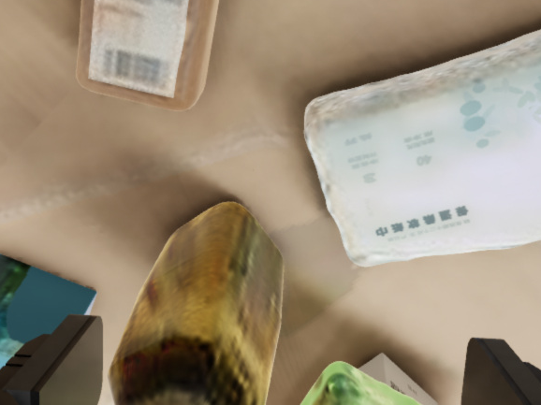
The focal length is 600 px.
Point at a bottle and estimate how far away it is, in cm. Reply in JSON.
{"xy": [211, 346], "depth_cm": 24.8}
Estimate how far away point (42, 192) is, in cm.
36.5
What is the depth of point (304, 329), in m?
0.393
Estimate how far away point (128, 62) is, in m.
0.275
